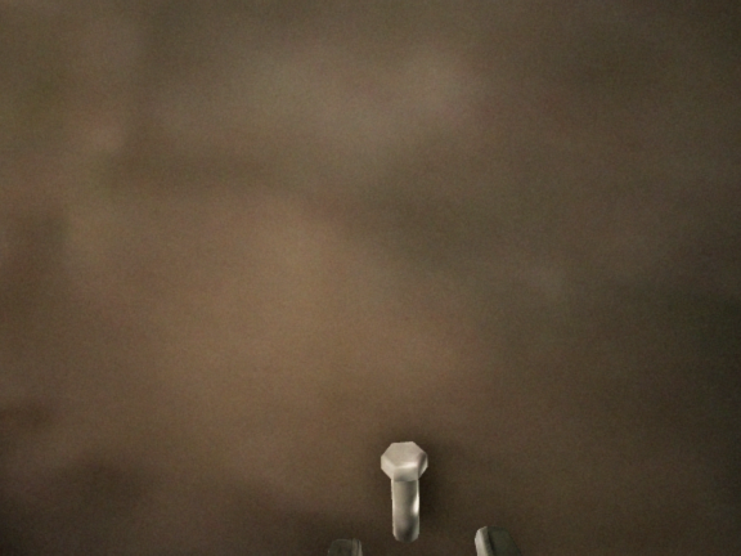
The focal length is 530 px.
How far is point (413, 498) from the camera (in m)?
0.105
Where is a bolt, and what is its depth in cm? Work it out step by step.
Location: (400, 461)
Edge pixels: (403, 442), (403, 542)
Size in the image = 542 - 442 = 100 px
Actual size ≈ 2.1 cm
Distance from the camera = focal length * actual size / size in the image = 530 * 2.1 / 100 = 11.1 cm
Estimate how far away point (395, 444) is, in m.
0.107
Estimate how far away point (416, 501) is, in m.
0.106
